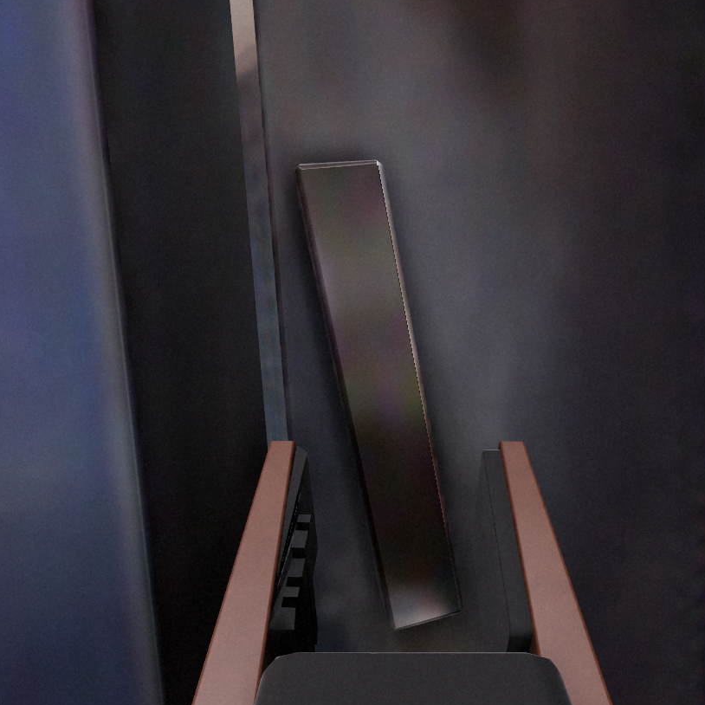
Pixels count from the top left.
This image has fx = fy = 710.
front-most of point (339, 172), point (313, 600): point (313, 600)
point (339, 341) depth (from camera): 14 cm
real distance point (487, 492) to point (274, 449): 4 cm
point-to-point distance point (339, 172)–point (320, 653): 10 cm
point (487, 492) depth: 11 cm
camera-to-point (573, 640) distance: 9 cm
